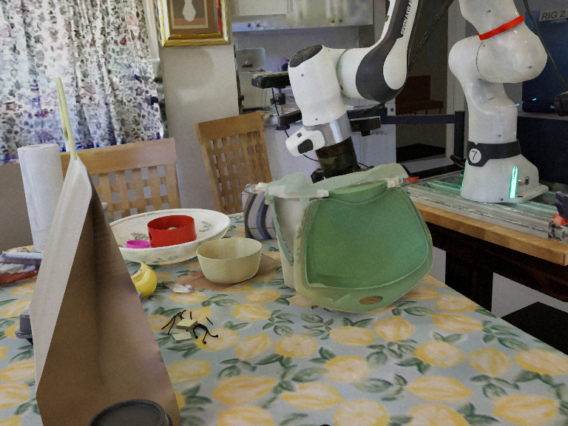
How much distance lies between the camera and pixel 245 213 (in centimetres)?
150.4

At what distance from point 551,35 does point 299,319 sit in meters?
1.056

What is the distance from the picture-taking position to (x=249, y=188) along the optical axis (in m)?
1.538

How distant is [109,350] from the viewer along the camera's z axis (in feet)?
2.340

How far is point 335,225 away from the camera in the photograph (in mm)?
1060

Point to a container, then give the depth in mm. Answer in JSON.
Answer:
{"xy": [295, 183], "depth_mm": 1045}

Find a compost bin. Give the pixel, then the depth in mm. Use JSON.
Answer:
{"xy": [351, 246], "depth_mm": 1067}

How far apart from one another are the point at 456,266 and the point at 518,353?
0.566m

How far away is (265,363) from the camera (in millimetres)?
922

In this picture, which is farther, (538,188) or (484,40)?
(538,188)

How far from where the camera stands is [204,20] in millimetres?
2603

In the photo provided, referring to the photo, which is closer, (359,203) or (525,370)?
(525,370)

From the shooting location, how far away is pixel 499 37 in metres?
1.260

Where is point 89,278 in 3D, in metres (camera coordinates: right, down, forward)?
(-0.231, 0.078, 0.684)

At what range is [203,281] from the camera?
4.154ft

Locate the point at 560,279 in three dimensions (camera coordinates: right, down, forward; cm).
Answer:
(57.6, 14.0, 120.1)

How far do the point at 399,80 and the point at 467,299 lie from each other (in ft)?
1.435

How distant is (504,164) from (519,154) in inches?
2.25

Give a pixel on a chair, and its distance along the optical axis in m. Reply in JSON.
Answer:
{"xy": [98, 166], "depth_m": 1.968}

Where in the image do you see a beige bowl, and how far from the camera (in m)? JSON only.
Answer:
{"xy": [217, 265], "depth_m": 1.215}

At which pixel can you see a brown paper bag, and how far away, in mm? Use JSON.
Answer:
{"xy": [80, 373], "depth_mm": 701}

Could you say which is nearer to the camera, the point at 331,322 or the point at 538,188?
the point at 331,322
